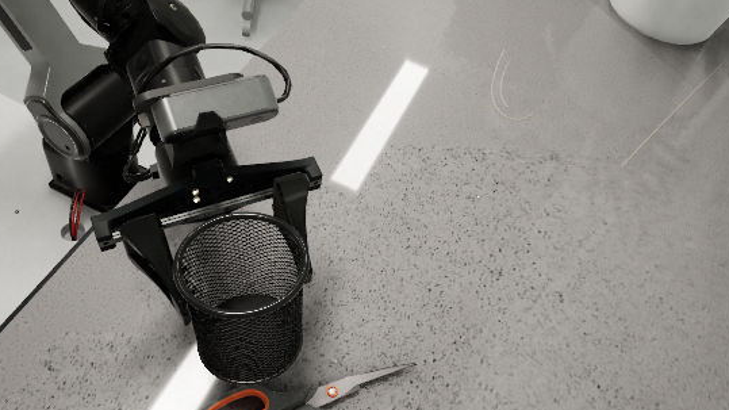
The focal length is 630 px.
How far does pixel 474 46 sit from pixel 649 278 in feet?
1.257

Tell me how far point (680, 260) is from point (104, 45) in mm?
1803

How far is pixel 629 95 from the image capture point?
0.864 m

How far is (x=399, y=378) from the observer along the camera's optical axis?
0.552m

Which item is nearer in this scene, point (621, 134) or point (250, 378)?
point (250, 378)

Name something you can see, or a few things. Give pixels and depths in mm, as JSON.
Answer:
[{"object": "black mesh container", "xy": [240, 355], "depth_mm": 432}]

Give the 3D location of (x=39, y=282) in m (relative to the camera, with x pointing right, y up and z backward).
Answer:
(-0.341, -0.081, -0.649)

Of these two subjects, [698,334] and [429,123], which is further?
[429,123]

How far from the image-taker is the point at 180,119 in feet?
1.305

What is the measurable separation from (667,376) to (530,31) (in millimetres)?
517

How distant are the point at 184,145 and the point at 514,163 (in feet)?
1.401

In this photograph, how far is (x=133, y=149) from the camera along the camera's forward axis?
20.06 inches

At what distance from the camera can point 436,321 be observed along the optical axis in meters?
0.594

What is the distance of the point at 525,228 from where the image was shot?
2.250ft

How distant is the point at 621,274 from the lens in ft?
2.203

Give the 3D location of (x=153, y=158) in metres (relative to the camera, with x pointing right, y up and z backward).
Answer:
(-0.583, 0.127, -1.724)

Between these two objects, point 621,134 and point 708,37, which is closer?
point 621,134

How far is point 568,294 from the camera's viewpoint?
2.108 feet
